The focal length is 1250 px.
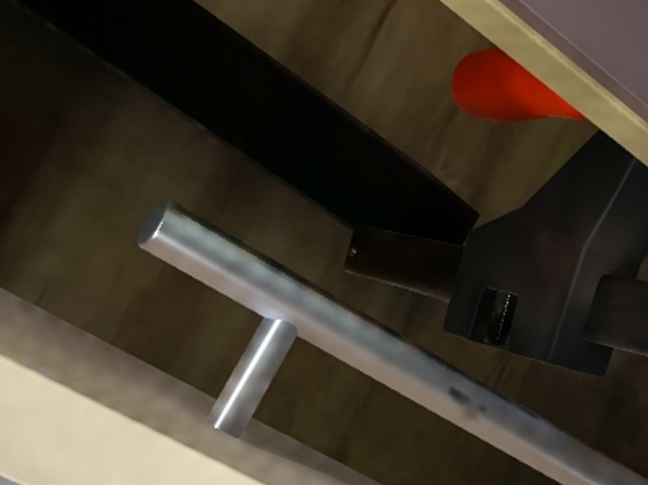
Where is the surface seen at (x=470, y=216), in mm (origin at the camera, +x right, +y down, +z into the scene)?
(123, -22, 1050)

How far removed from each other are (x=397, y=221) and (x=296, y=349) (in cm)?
18.5

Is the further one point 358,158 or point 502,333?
point 358,158

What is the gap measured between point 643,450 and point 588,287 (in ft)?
3.29

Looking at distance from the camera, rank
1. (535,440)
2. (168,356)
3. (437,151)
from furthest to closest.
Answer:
(437,151) > (168,356) > (535,440)

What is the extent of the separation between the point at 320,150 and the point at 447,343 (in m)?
0.29

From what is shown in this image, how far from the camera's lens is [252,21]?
1.07 m

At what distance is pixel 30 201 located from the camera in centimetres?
102.0

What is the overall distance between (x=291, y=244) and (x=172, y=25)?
26.3 cm

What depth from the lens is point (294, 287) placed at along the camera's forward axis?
0.891 ft

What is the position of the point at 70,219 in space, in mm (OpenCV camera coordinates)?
(-207, -18, 1034)

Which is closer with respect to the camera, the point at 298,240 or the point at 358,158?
the point at 358,158

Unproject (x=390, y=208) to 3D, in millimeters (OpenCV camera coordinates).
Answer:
(53, -27, 999)

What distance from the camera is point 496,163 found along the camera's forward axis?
1180mm

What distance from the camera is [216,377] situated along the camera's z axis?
1.10 meters

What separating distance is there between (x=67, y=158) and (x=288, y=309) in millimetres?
787

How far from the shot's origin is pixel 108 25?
89.9 centimetres

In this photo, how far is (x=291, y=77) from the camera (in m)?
0.95

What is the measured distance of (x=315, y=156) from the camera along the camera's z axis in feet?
3.18

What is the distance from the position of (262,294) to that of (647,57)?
0.309ft

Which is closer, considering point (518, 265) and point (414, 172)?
point (518, 265)

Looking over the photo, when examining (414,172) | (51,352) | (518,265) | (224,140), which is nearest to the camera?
(51,352)

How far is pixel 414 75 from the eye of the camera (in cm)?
113.8
